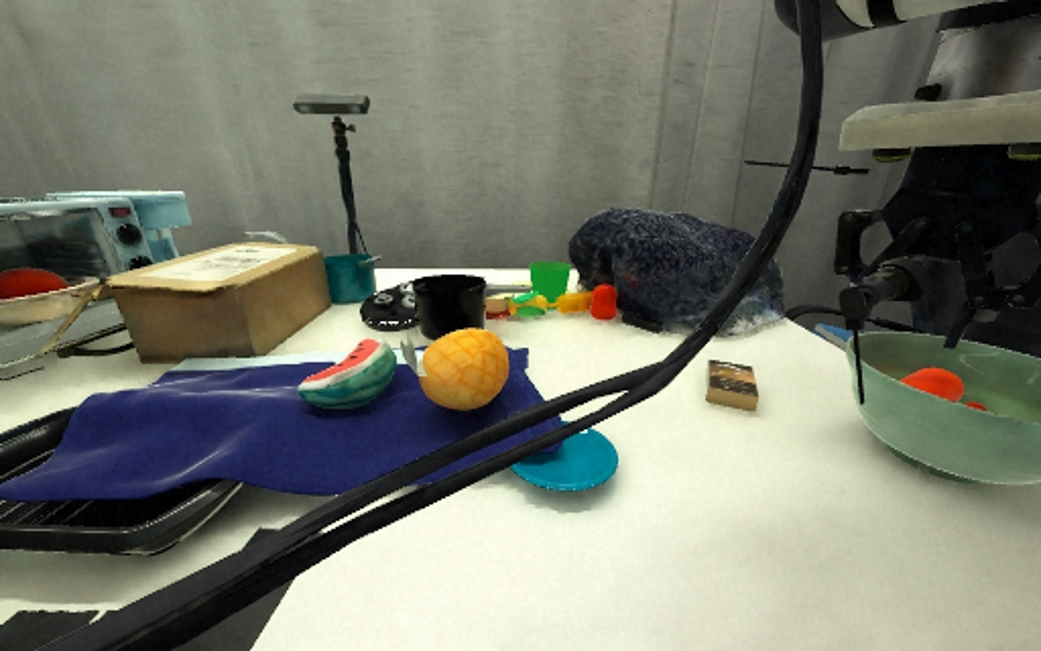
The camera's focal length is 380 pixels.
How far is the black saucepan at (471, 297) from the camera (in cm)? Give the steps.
Actual span ≈ 17.7 cm
Edges: (417, 311), (529, 284)
Span in the image = √((529 − 417)² + (311 − 284)²) = 115 px
Distance = focal length × actual span ÷ span in the image = 380 × 17.7 ÷ 115 = 58.5 cm
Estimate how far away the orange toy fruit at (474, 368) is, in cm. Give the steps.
Actual span ≈ 9.2 cm
Edges: (414, 374), (508, 366)
Span in the image = √((508 − 414)² + (374 − 366)²) = 94 px
Distance = focal length × actual span ÷ span in the image = 380 × 9.2 ÷ 94 = 37.2 cm
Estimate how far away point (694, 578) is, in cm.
24.0
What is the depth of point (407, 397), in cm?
41.4
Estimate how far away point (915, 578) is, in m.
0.239
